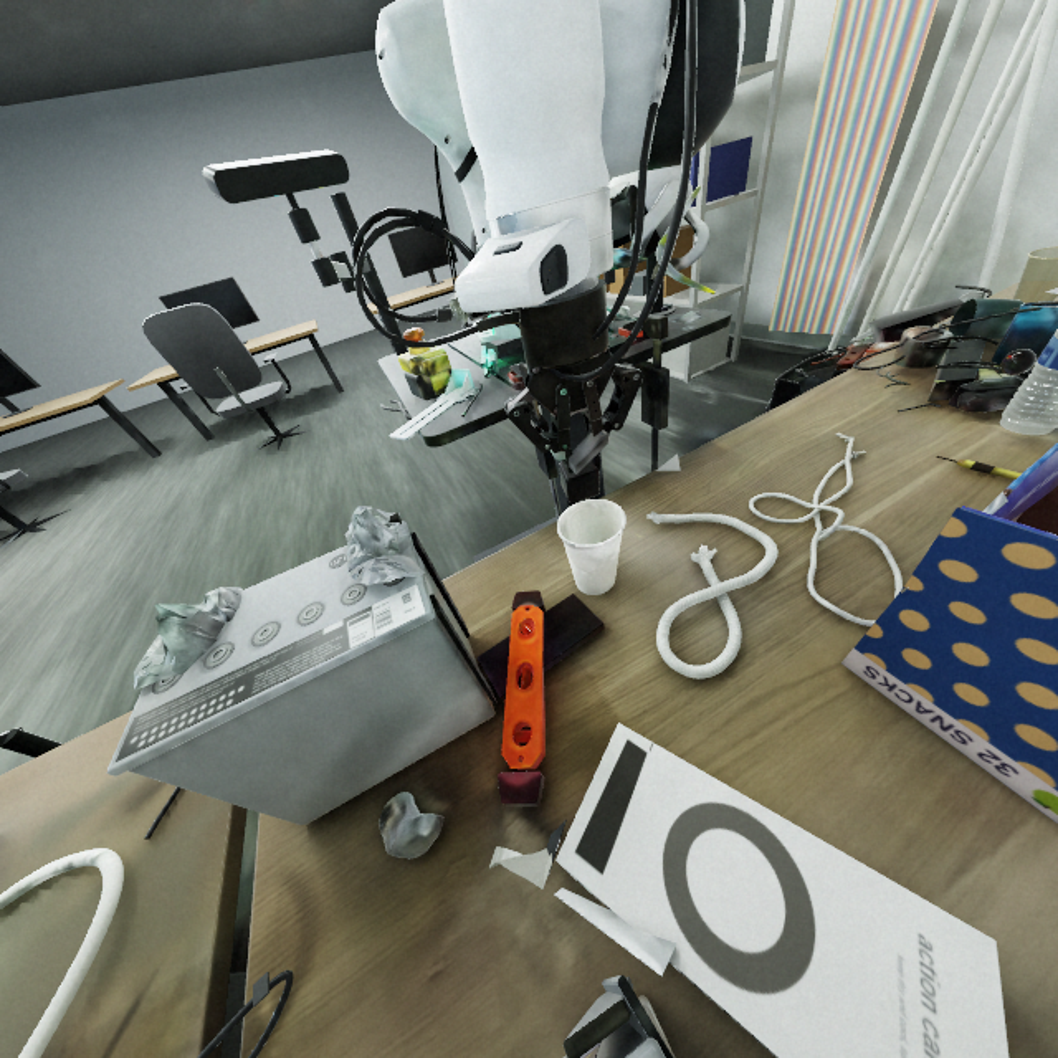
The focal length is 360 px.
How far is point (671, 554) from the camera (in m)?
0.53
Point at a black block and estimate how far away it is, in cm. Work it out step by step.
Pixel: (579, 620)
Opposite edges: (547, 611), (575, 649)
Size in pixels = sqrt((575 - 547)^2 + (649 - 611)^2) = 47 px
True size ≈ 6.4 cm
Depth = focal length * true size / size in pixels = 360 * 6.4 / 47 = 49.0 cm
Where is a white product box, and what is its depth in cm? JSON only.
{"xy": [819, 915], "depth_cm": 22.6}
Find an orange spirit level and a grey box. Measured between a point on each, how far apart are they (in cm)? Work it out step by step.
Orange spirit level: at (526, 705), depth ≈ 39.2 cm
Grey box: at (381, 637), depth ≈ 27.0 cm
Gap in the image plane ≈ 15.4 cm
Depth gap = 39.2 - 27.0 = 12.2 cm
Straight-line distance = sqrt(gap in the image plane^2 + depth gap^2) = sqrt(15.4^2 + 12.2^2) = 19.6 cm
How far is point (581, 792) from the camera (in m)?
0.34
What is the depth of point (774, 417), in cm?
74.3
